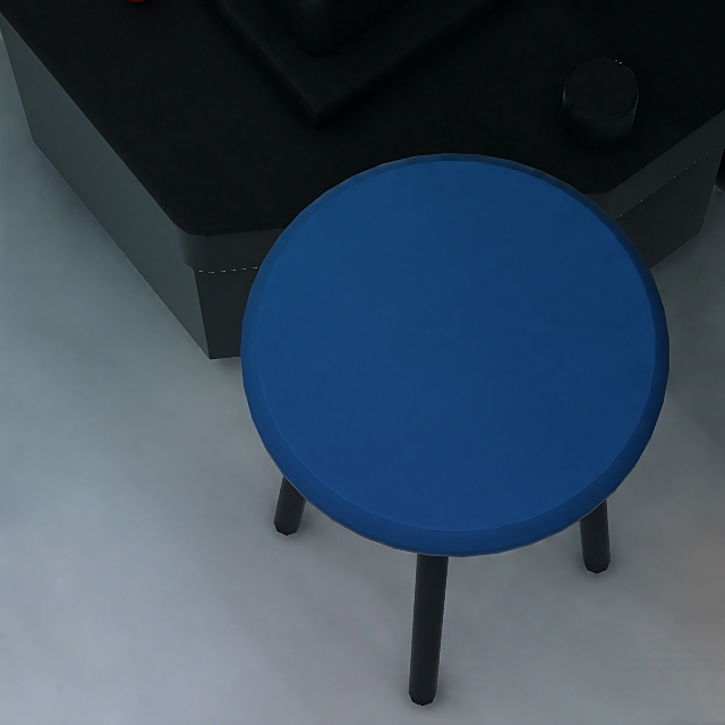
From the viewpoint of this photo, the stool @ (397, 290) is 1.64m away.
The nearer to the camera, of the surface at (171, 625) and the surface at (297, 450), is the surface at (297, 450).
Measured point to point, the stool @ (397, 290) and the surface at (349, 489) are 0.14m apart.
